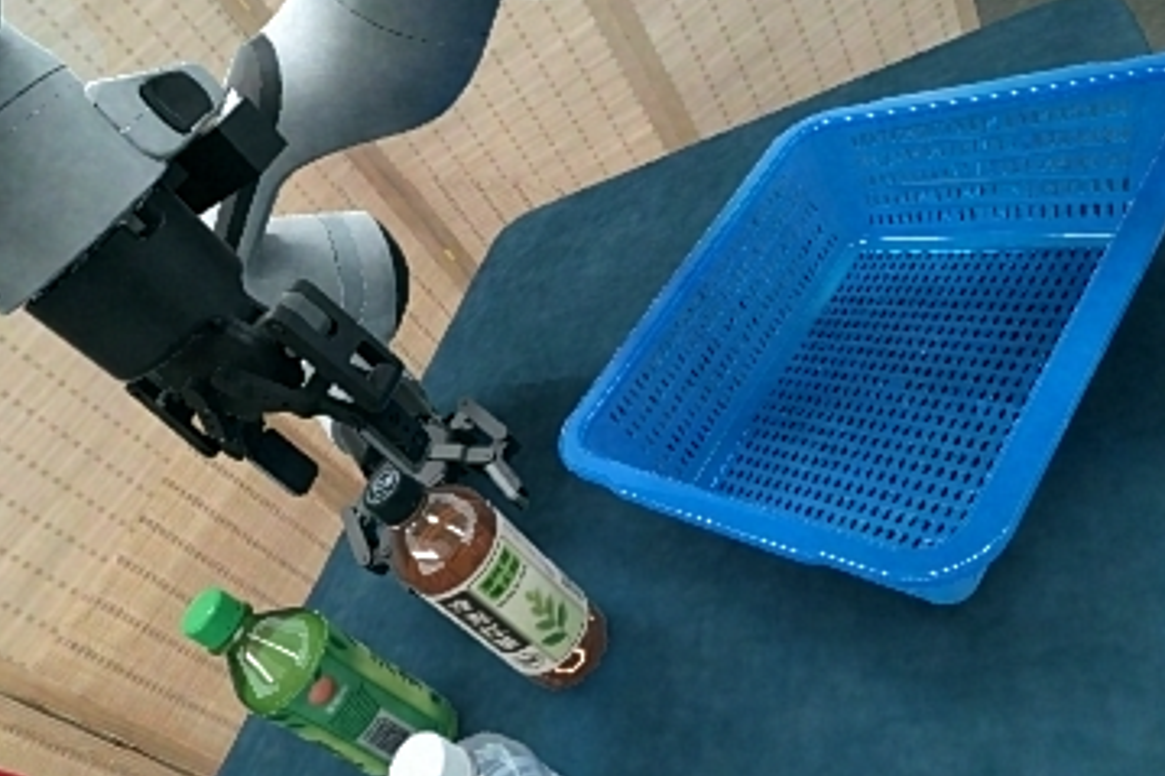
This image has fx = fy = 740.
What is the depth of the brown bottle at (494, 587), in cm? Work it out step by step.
Real span ~ 6.4 cm
Opposite edges: (460, 625), (534, 545)
Span in pixels = sqrt((534 - 460)**2 + (625 - 545)**2) = 109 px
Depth = focal length * real span / span in pixels = 740 * 6.4 / 109 = 43.4 cm
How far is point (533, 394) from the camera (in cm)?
73.9
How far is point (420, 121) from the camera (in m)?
0.460
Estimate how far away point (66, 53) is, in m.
1.053
